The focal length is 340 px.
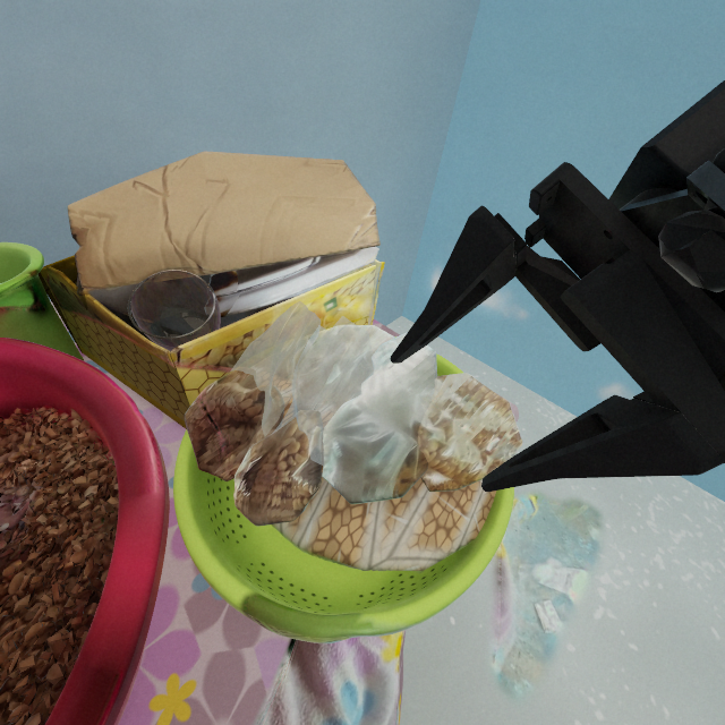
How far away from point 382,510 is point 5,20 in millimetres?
874

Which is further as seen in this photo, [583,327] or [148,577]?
[148,577]

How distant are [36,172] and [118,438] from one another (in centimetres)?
69.6

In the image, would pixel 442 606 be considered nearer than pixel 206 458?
Yes

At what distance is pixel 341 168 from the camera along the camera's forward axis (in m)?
0.57

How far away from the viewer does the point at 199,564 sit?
0.838 ft

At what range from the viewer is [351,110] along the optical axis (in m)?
1.09

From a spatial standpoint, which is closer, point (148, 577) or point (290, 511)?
point (148, 577)

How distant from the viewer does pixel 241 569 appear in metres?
0.30

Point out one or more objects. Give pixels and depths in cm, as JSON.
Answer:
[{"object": "large pink bowl", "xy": [93, 668], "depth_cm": 15.8}, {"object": "clear drinking glass", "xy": [188, 296], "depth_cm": 41.7}, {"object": "brown cardboard sheet", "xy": [273, 199], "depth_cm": 45.6}]

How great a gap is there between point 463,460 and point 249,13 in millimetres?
1008

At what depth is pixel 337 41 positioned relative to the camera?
929 mm

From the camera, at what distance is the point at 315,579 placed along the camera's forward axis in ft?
1.13

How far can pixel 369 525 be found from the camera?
305 millimetres

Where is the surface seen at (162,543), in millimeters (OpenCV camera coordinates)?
(-119, 108, 206)

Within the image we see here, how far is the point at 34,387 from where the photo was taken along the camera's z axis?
0.954 feet

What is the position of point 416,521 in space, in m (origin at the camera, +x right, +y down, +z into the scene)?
(0.048, 0.142, 0.307)

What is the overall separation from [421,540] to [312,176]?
512mm
